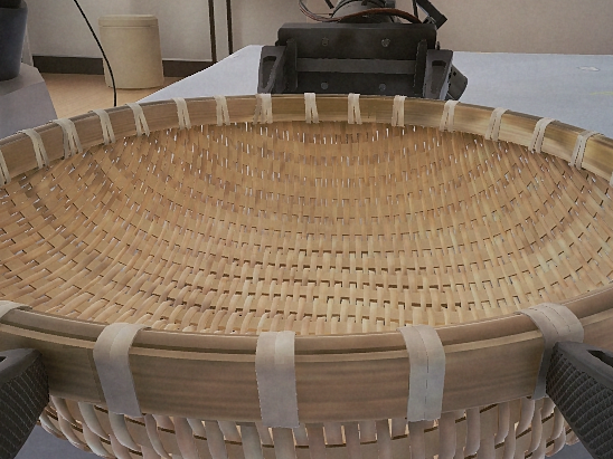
Seen from the camera, the surface at <379, 183> lies at a depth of 348mm.
Looking through the camera, the surface at <31, 345> is about 104mm away.
The camera sees the surface at <451, 115> at a depth of 323mm.
From the lens, the surface at <340, 277> is about 288mm away.
